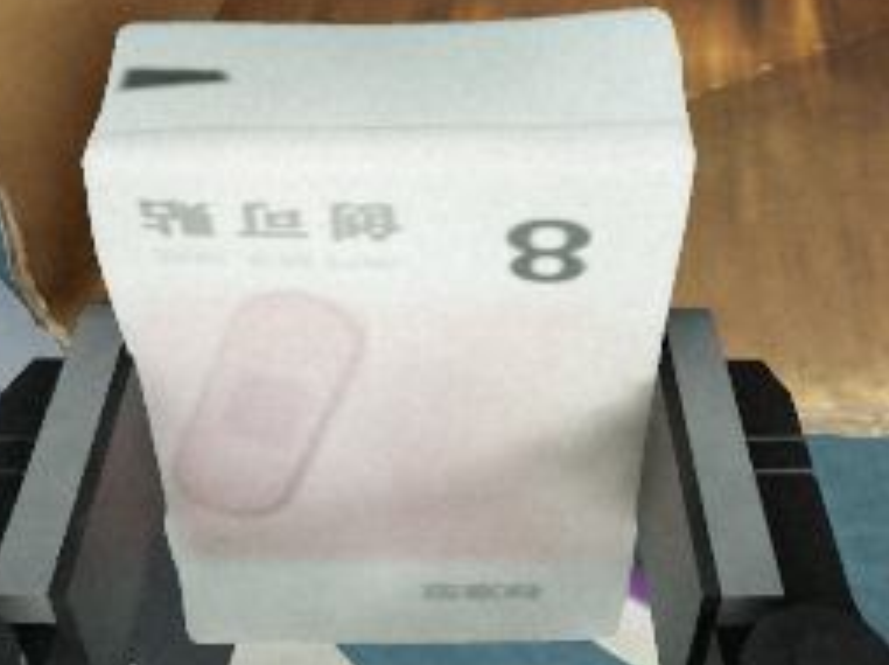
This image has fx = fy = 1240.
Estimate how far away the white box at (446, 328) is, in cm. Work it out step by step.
Real size ≈ 5.1 cm
Edges: (122, 338), (664, 322)
Size in pixels = √((664 - 122)² + (338 - 322)²) = 542 px
Depth = focal length · real size / size in pixels = 1240 · 5.1 / 542 = 11.7 cm
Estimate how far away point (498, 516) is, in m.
0.13
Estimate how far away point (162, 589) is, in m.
0.63
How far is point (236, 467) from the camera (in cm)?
12.9
